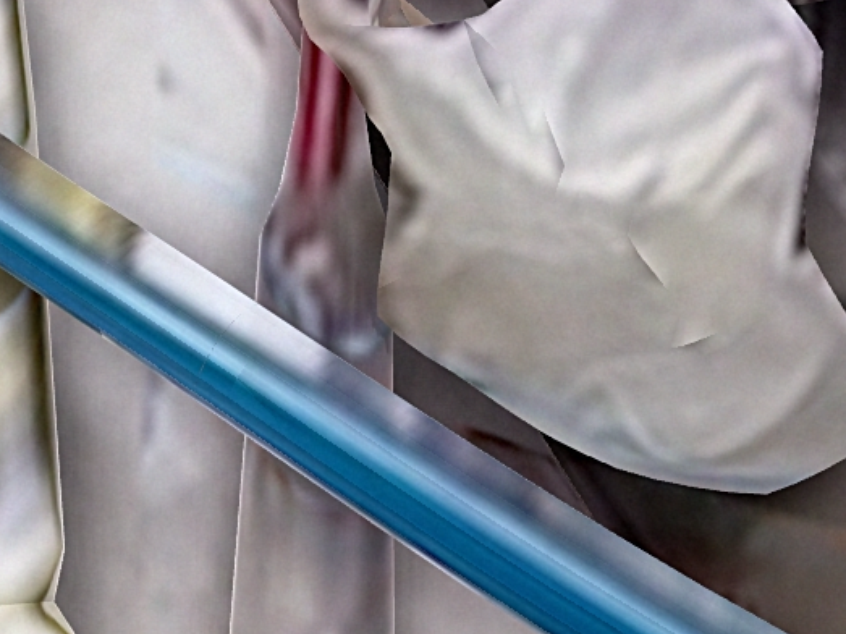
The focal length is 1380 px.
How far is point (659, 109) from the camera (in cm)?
12.6
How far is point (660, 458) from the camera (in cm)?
13.4
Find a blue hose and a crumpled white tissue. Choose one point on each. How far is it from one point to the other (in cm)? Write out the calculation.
Blue hose: pixel (70, 230), depth ≈ 12.3 cm
Crumpled white tissue: pixel (563, 245), depth ≈ 12.4 cm
Offset in the image plane ≈ 4.4 cm
Depth offset = 12.4 - 12.3 = 0.1 cm
Distance = √(offset in the image plane² + depth offset²) = √(4.4² + 0.1²) = 4.4 cm
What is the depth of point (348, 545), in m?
0.127
